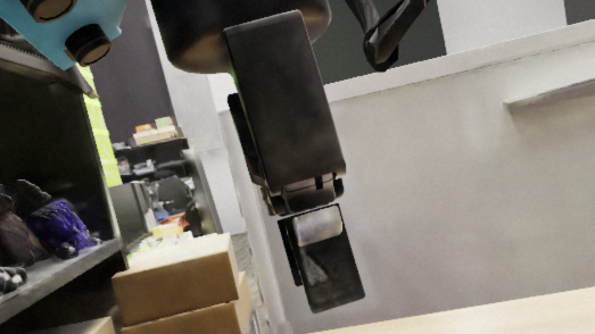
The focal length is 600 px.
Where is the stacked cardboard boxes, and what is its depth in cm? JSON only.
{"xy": [193, 282], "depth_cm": 124.5}
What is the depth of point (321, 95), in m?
0.195
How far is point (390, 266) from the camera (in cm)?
162.7
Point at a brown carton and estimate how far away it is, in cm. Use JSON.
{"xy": [230, 316], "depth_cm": 125.7}
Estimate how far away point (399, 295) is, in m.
1.638
